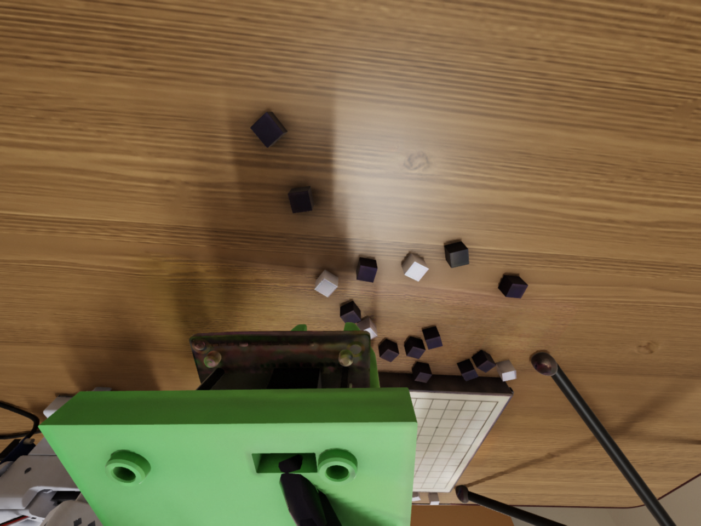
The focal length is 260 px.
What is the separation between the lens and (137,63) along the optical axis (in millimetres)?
116

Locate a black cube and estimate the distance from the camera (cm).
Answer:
(300, 198), 13.7 cm

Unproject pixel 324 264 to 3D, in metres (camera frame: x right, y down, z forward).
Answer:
(-0.017, 0.001, 0.169)

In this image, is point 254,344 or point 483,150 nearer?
point 254,344

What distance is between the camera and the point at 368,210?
0.15 m

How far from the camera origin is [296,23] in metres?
0.11

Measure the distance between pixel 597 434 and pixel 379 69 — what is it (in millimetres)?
294

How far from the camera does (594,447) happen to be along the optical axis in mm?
291

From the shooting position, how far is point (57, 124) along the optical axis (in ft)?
0.42

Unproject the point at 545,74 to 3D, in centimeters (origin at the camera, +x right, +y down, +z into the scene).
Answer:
(8.9, -8.6, 12.0)

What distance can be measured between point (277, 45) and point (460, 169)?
10.4 centimetres

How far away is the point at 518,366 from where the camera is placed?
8.72 inches

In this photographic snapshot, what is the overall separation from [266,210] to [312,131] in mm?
50

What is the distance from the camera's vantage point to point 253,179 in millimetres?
142

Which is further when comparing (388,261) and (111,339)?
(111,339)

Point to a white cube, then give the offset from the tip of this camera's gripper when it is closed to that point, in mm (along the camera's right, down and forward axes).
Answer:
[417,264], offset (50, -34, 19)

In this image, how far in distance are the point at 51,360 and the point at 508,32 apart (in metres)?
0.37

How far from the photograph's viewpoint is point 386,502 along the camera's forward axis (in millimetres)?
37
